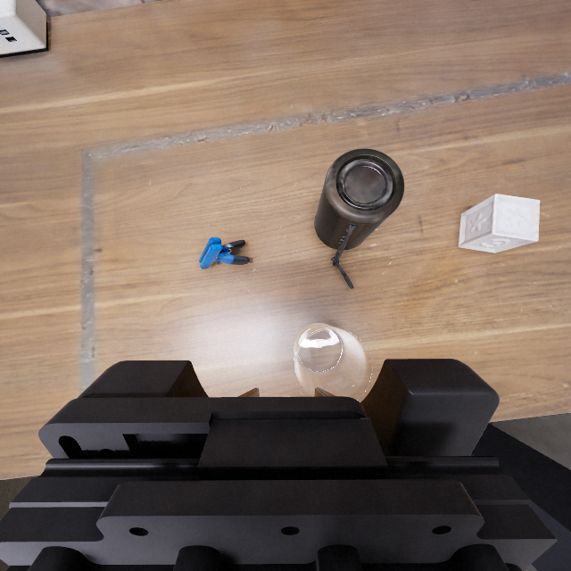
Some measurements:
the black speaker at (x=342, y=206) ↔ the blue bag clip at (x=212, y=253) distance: 154 millimetres.
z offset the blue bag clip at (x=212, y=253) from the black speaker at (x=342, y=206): 45 millimetres.
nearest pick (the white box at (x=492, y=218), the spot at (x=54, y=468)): The spot at (x=54, y=468).
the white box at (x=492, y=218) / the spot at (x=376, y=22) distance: 383 millimetres.
